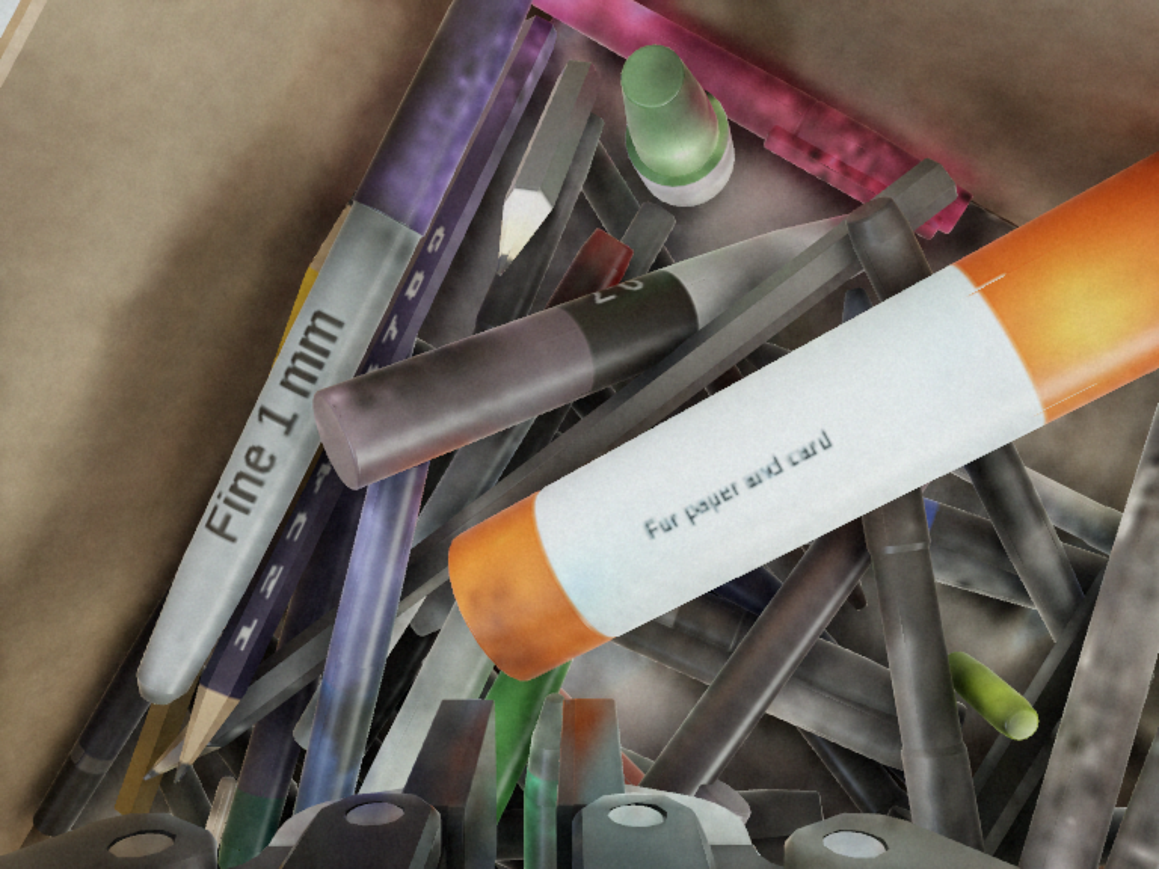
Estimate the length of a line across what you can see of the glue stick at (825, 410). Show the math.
Real size ≈ 2.3 cm
Opposite edges: (792, 351), (878, 507)
Size in pixels = √((878 - 792)² + (507 - 351)²) = 178 px
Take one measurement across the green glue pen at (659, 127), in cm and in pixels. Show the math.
Real size ≈ 1.8 cm
Opposite edges: (624, 135), (725, 114)
Size in pixels = √((725 - 624)² + (135 - 114)²) = 103 px
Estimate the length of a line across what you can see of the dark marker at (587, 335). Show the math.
Real size ≈ 1.4 cm
Opposite edges: (575, 299), (606, 387)
Size in pixels = √((606 - 575)² + (387 - 299)²) = 93 px
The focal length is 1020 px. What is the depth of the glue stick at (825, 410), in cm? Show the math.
Depth = focal length · real size / size in pixels = 1020 · 2.3 / 178 = 13.2 cm
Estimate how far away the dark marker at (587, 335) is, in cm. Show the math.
Depth = focal length · real size / size in pixels = 1020 · 1.4 / 93 = 15.4 cm
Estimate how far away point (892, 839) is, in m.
0.087
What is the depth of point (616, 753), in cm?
11.4
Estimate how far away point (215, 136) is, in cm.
14.3
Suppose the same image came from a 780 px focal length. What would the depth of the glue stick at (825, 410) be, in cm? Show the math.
Depth = focal length · real size / size in pixels = 780 · 2.3 / 178 = 10.1 cm
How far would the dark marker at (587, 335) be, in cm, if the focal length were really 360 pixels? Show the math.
Depth = focal length · real size / size in pixels = 360 · 1.4 / 93 = 5.4 cm
